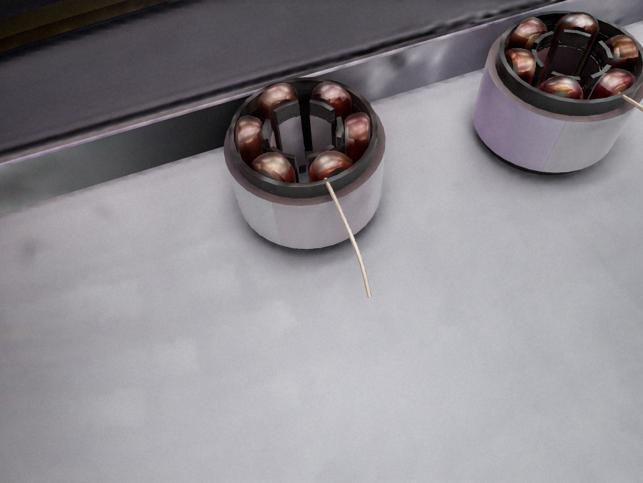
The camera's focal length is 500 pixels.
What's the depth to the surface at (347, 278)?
11.6 cm
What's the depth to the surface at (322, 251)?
12.0 cm
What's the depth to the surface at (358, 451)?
9.6 cm
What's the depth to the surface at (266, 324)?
11.1 cm
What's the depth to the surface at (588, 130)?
11.2 cm
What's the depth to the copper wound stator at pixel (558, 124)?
11.2 cm
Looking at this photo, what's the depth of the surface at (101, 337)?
11.1 cm
